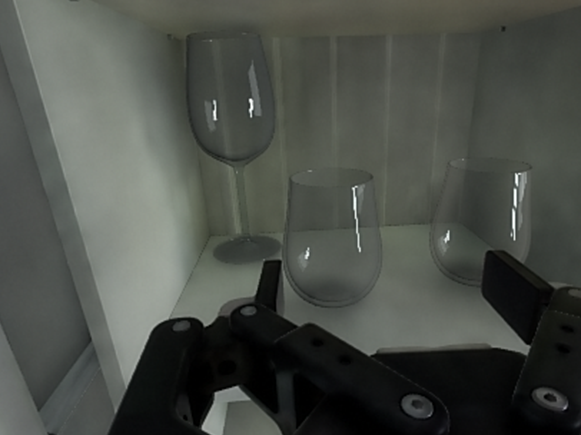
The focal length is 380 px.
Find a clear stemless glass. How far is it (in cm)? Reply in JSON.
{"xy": [337, 275], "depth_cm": 29.8}
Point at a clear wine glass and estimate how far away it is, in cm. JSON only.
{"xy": [242, 119], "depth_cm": 36.2}
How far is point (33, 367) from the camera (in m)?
0.429
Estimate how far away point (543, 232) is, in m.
0.354
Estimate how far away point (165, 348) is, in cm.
9.6
